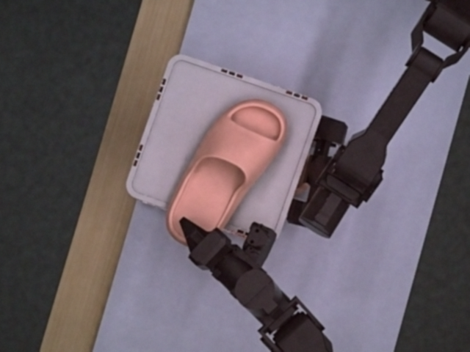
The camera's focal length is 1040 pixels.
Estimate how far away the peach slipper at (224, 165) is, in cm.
162.3
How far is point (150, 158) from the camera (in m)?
1.666
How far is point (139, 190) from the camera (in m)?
1.663
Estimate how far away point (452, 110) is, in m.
1.849
